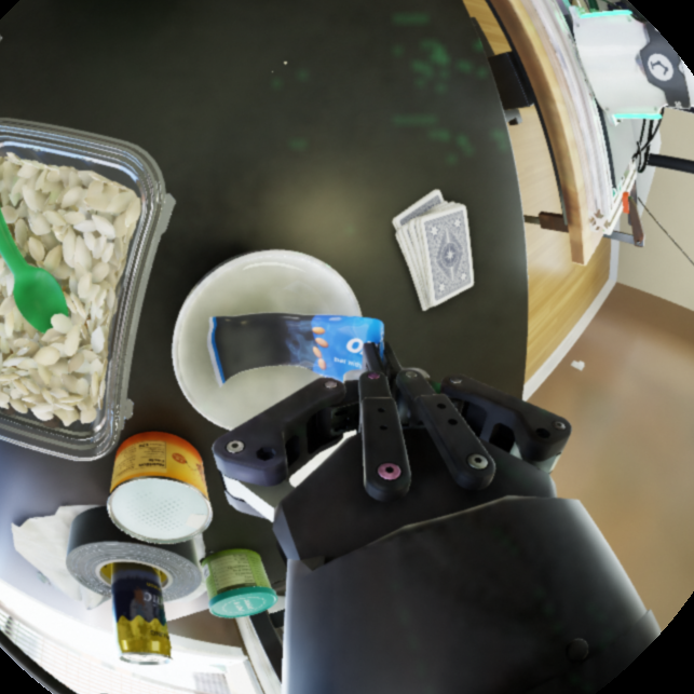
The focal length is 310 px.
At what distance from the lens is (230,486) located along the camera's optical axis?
0.085 m

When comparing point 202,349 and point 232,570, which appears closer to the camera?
point 202,349

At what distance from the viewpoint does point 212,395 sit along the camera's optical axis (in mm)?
187

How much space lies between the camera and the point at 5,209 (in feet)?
0.276

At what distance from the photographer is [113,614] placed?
0.508 ft

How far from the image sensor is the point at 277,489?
82 mm

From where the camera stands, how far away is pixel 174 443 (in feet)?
0.719

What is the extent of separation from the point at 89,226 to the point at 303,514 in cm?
17.5

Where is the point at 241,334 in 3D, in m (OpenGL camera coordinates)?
(-0.066, 0.008, -0.186)

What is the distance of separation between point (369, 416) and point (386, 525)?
37 mm

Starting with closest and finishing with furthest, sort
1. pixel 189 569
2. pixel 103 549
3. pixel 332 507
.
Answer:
pixel 332 507 → pixel 103 549 → pixel 189 569

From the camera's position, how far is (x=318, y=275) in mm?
190

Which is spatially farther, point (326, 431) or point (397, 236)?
point (397, 236)

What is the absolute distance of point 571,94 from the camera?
23.1cm

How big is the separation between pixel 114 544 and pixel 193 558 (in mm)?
88

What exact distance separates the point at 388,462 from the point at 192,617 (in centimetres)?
194.5

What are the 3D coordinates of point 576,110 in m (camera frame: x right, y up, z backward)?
(0.314, 0.303, -0.245)

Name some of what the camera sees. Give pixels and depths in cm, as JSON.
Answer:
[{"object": "tin", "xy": [147, 504], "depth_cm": 17.9}, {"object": "snack wrapper", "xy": [332, 336], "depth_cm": 18.2}, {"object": "green spoon", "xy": [31, 296], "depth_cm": 11.1}]
